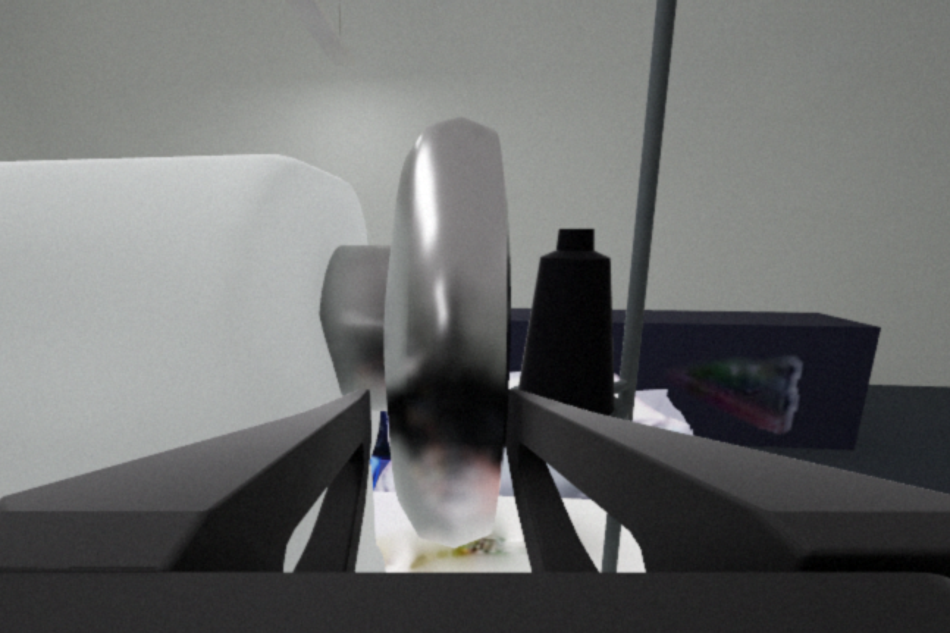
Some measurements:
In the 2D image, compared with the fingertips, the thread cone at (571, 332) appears higher.
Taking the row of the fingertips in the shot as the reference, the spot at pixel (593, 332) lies above it.
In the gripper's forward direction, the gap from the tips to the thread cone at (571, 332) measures 18 centimetres.
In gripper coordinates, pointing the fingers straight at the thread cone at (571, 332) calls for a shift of 10 centimetres to the right and 5 centimetres down.
